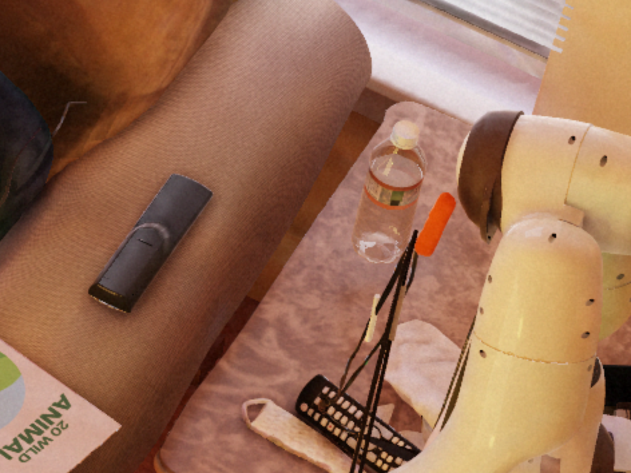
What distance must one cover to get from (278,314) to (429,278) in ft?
0.61

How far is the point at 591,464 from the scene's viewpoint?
12.763 ft

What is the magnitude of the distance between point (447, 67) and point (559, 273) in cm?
135.5

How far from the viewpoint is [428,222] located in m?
3.63

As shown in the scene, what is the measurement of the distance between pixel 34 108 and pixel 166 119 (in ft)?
0.63

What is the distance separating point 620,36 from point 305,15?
1.186 feet

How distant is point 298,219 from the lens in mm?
5169

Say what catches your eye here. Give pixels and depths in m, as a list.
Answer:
- black remote control (169, 214): 4.377 m
- clear plastic water bottle (379, 222): 4.528 m

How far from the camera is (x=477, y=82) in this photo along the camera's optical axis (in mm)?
4871

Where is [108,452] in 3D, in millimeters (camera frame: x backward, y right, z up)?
(-4227, -213, -223)

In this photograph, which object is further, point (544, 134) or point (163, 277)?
point (163, 277)

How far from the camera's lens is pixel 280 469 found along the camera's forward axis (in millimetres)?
4370

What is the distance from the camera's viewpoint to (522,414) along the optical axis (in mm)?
3577

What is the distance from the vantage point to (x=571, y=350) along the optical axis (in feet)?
11.70

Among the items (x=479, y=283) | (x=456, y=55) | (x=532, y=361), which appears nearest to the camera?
(x=532, y=361)

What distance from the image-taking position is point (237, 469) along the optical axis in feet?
14.31

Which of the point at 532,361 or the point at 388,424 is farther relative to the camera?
the point at 388,424

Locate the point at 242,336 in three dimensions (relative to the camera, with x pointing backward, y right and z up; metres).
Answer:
(-4.486, -0.080, -0.109)
